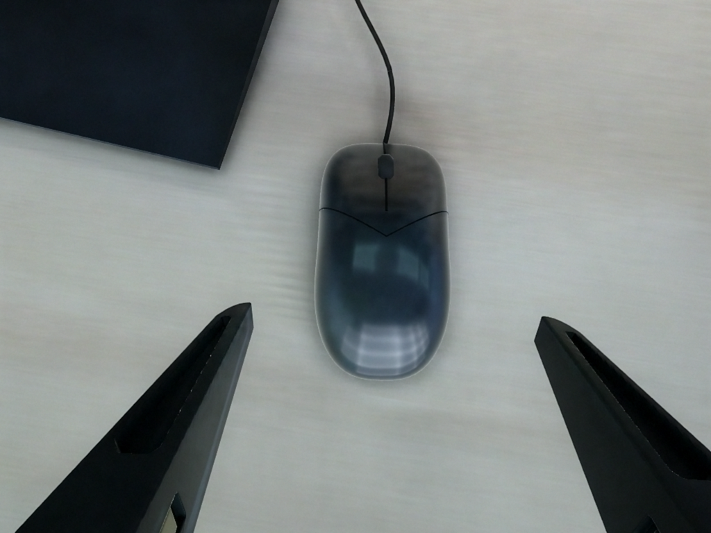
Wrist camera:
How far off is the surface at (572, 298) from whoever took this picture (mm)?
183 millimetres
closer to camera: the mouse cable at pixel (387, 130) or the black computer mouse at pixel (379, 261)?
the black computer mouse
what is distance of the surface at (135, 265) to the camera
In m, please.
0.185 metres
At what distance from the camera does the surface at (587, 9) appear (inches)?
8.4 inches
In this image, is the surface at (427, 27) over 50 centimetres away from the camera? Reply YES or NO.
NO
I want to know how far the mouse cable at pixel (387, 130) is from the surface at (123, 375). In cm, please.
15.1 centimetres
